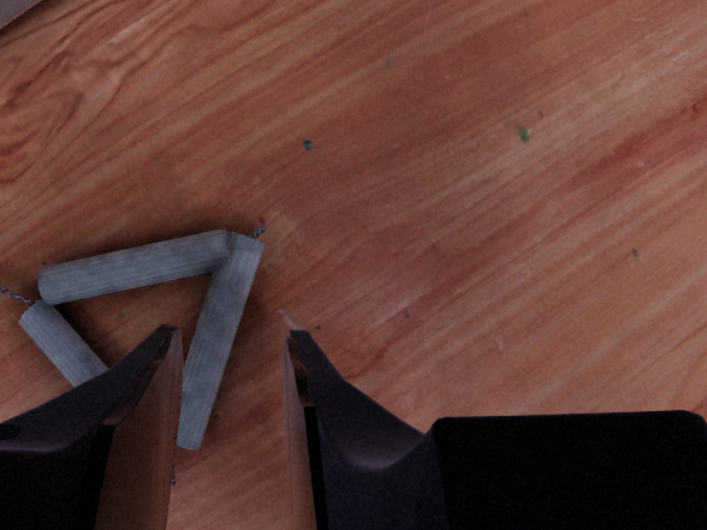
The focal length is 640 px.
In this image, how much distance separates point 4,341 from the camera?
16.8 cm

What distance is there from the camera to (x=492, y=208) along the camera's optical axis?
0.621 ft

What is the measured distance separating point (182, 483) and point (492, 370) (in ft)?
0.326

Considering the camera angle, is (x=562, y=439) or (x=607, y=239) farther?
(x=607, y=239)

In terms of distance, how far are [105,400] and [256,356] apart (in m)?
0.093

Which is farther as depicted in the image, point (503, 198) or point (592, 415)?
point (503, 198)

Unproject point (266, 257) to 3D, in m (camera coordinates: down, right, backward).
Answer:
(-0.002, -0.025, -0.179)

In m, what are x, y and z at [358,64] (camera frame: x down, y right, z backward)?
(-0.060, 0.002, -0.184)

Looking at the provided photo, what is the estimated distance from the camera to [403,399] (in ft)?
0.607

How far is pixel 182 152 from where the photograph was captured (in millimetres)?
176

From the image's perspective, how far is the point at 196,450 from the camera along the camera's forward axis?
0.176m

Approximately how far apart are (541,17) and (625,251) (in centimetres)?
8.0

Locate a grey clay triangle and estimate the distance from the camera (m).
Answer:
(186, 258), 0.165 m

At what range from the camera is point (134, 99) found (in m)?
0.174

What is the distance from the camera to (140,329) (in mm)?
174

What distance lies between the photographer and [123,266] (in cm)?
16.3

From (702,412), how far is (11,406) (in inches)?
9.11

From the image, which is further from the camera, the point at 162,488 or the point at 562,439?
the point at 162,488
